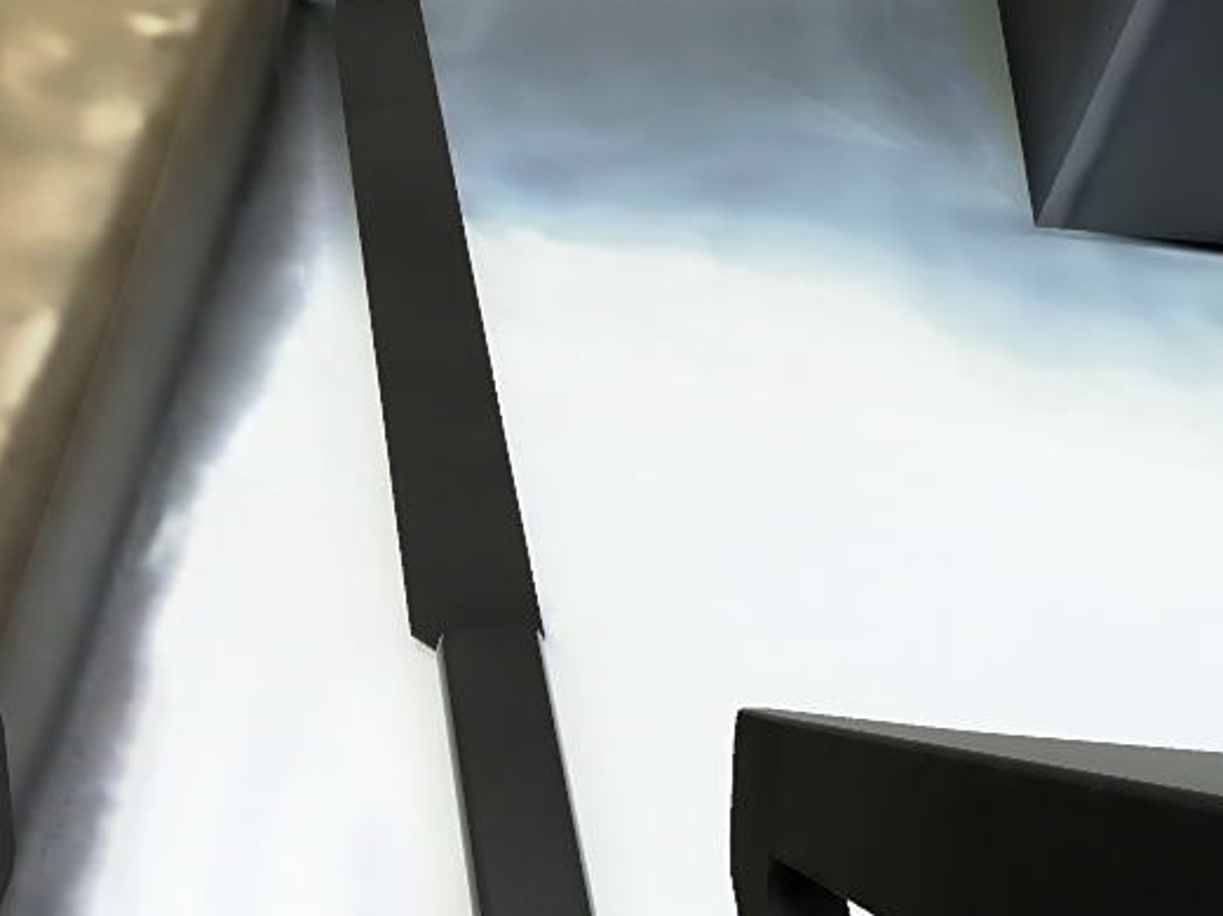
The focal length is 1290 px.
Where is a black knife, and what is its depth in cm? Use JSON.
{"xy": [489, 743], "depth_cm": 21.2}
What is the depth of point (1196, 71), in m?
0.263
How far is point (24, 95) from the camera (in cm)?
26.4
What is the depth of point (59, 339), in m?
0.225
